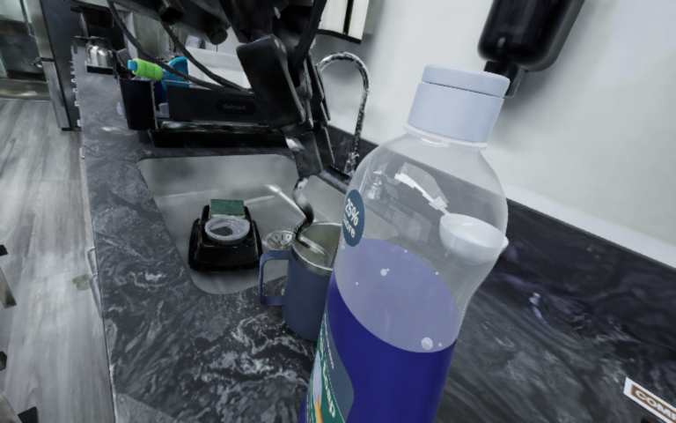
Q: Can you tell how far the curved metal utensil seen at (305, 224) is from the camera? Roughly is fine.
A: The curved metal utensil seen at (305, 224) sits about 28 centimeters away.
Q: Please determine how far apart the black dish rack seen at (243, 107) and point (231, 152) are. Roughly is fine.
A: Close to 13 centimeters.
Q: Does the clear lid seen at (226, 227) appear closer to the camera than the black dish rack seen at (243, 107) in this picture? Return a boolean.
A: true
Q: Which sits in front relative to the camera, the cutlery caddy seen at (138, 110) or the black container seen at (213, 260)?
A: Pretty sure it's the black container.
Q: From the camera's point of view, is point (543, 71) or point (224, 411) farther away?
A: My answer is point (543, 71).
Q: Depth estimate for point (541, 315), please. Roughly is fine.
A: 40 centimeters from the camera.
Q: Tell me the distance between the camera and point (558, 115). Roughly is fine.
A: About 46 centimeters.
Q: I'd like to know how much farther point (400, 68) is than point (141, 179) from where the camera is. Roughly is fine.
A: Around 11 centimeters deeper.
